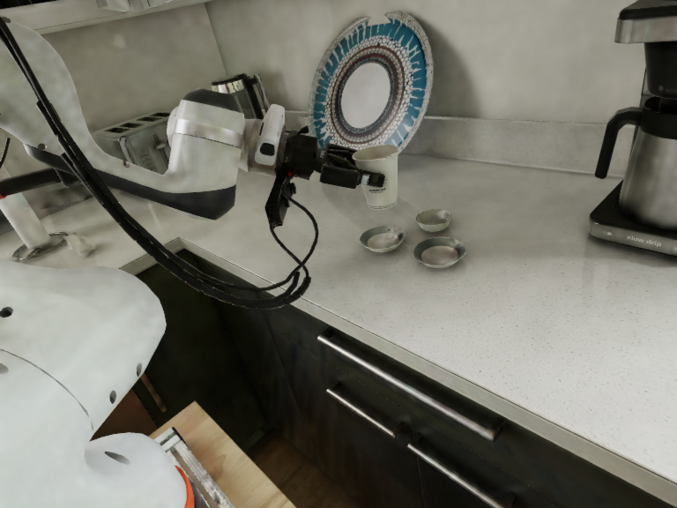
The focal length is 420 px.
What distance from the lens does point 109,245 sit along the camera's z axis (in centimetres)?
108.4

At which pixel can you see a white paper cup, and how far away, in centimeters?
(364, 158), 73.9 centimeters

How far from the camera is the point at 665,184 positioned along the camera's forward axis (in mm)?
607

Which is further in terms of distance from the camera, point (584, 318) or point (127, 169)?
point (584, 318)

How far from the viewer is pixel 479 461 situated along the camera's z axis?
0.637 m

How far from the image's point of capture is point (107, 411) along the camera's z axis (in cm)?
32.8

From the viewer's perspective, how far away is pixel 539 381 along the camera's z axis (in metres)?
0.501

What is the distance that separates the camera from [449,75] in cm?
104.4

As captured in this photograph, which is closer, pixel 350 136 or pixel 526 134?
pixel 526 134

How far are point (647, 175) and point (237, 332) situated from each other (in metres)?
0.990

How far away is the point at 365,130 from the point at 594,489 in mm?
911

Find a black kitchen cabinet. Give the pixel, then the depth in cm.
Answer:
(343, 442), 102.4 cm

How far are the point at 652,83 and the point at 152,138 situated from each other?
1225 mm

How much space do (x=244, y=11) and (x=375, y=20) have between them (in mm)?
580

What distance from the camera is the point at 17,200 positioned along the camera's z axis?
42.43 inches

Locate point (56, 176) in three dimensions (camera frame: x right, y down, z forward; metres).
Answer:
(-0.494, -0.135, 0.738)

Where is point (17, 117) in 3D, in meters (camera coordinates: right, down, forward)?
(-0.337, -0.143, 0.441)

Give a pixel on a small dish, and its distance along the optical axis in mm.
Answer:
(439, 253), 758 mm

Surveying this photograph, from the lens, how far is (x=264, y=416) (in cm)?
145.8

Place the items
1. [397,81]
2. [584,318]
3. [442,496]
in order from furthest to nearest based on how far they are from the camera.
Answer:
[397,81]
[442,496]
[584,318]
